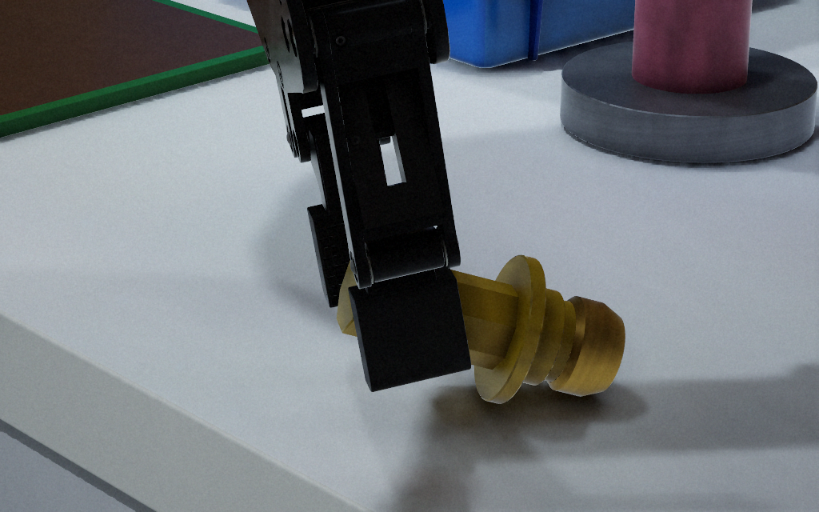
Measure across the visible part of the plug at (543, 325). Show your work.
Actual size ≈ 2.6 cm
Opposite edges: (529, 256), (557, 391)
Apparent size = √((557 - 529)² + (391 - 256)²) = 138 px
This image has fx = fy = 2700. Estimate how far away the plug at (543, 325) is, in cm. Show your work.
Depth = focal length · actual size / apparent size = 2700 · 2.6 / 138 = 50.9 cm
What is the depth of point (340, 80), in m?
0.434
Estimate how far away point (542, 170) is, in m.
0.629
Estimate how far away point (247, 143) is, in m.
0.642
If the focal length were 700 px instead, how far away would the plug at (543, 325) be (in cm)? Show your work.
Depth = focal length · actual size / apparent size = 700 · 2.6 / 138 = 13.2 cm
